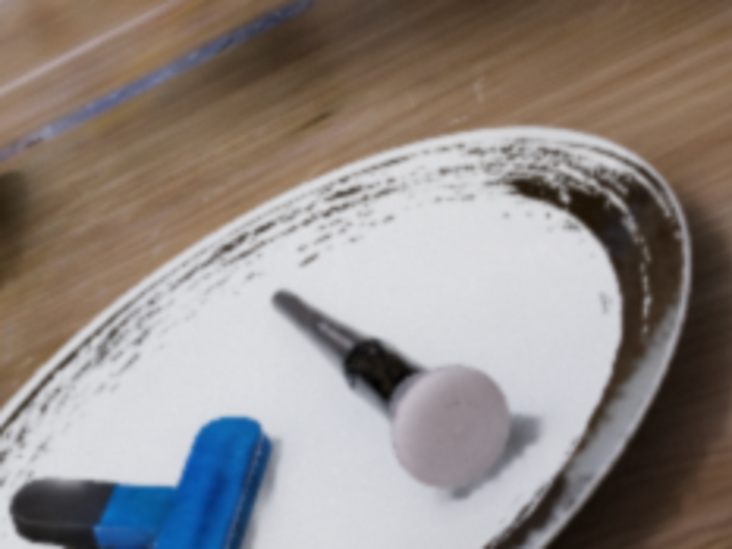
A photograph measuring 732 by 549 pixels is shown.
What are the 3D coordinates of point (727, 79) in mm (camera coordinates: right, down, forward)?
(114, -62, 550)

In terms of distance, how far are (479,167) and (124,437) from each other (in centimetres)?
14.4

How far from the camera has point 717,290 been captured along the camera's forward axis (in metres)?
0.463

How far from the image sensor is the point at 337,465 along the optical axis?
48.1 cm

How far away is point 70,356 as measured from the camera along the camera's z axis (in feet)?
1.959

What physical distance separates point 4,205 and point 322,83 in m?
0.180

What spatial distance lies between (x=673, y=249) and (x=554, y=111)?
5.90 inches

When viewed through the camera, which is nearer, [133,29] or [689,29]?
[689,29]

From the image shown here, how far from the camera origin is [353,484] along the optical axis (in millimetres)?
470

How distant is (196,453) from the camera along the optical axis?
1.622 feet

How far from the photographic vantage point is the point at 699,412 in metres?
0.426

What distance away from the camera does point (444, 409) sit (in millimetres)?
432

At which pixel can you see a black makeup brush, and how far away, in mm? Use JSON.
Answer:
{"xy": [438, 453], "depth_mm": 433}

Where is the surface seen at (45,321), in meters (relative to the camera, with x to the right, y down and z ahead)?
(-0.126, 0.019, 0.680)

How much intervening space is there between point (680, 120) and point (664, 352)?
0.146 metres

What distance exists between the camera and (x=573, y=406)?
0.444 m
